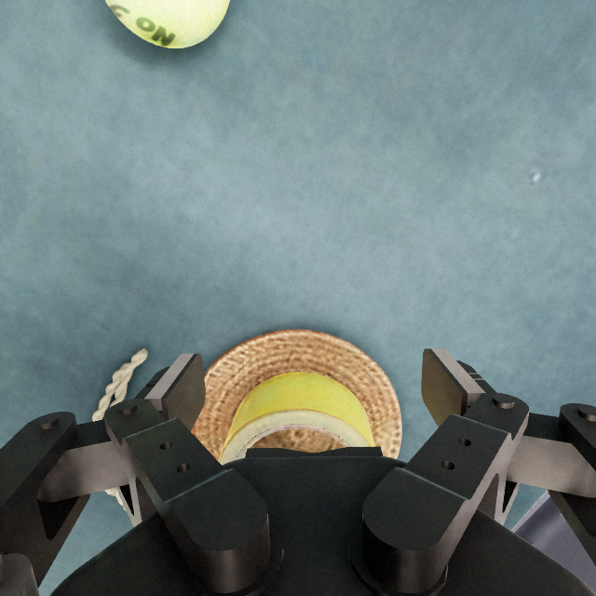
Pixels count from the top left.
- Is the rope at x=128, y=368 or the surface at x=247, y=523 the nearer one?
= surface at x=247, y=523
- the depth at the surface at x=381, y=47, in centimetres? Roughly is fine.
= 22
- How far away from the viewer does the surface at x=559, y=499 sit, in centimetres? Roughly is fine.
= 10
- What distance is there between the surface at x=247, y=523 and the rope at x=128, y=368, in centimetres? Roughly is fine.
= 24
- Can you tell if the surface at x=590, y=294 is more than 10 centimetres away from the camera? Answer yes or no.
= yes
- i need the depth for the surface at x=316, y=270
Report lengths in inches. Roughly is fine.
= 10
